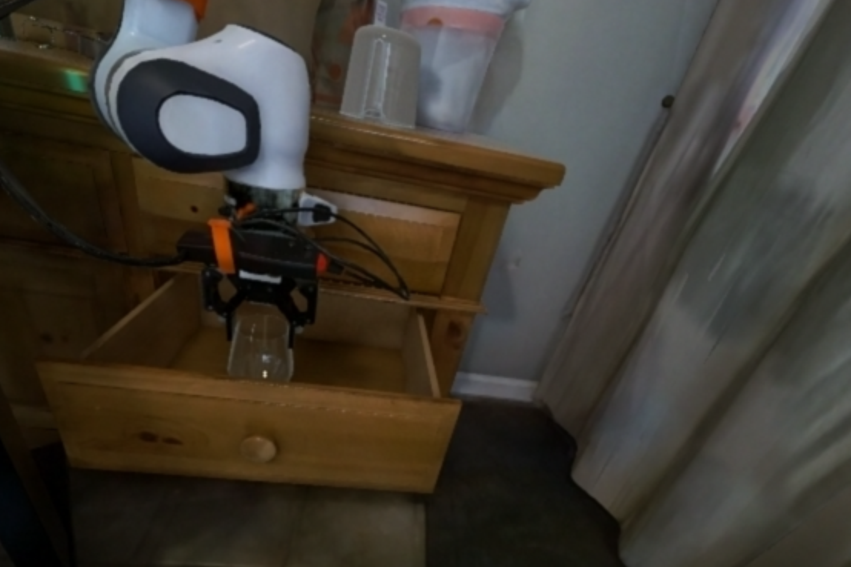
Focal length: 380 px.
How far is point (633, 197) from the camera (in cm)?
109.2
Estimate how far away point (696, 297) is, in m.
0.829
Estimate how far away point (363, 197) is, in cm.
64.1
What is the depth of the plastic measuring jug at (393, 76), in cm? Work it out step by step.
True span ≈ 11.2 cm
Endpoints: (348, 68), (419, 81)
Span in the image = √((419 - 348)² + (81 - 68)²) = 72 px
Depth = focal length × true span / span in the image = 380 × 11.2 / 72 = 59.1 cm
